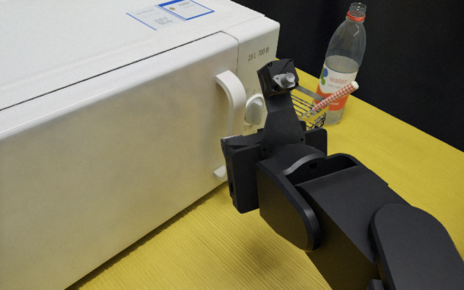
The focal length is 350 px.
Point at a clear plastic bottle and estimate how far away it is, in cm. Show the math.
Location: (340, 45)
Edges: (328, 46), (363, 56)
Span in pixels = sqrt((363 - 328)^2 + (56 - 46)^2) = 36 px
True span ≈ 6.1 cm
Distance = focal length * true span / span in pixels = 350 * 6.1 / 36 = 59.3 cm
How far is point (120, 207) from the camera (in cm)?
40.6
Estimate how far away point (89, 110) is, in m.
0.308
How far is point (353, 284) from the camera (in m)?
0.218
